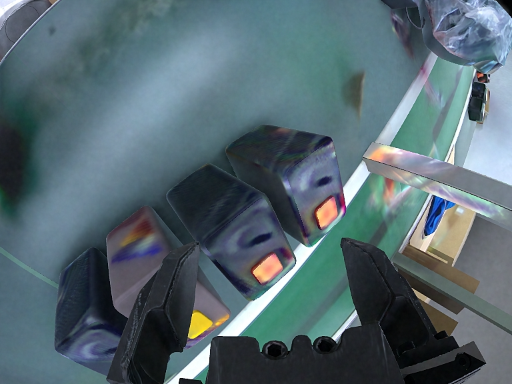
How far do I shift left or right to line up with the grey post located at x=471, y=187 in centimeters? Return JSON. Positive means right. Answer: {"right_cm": 27.0}
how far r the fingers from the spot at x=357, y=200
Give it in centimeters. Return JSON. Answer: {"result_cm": 33.4}
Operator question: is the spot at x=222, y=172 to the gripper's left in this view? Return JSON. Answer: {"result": true}
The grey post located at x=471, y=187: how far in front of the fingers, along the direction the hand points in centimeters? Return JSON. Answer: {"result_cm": 10.5}
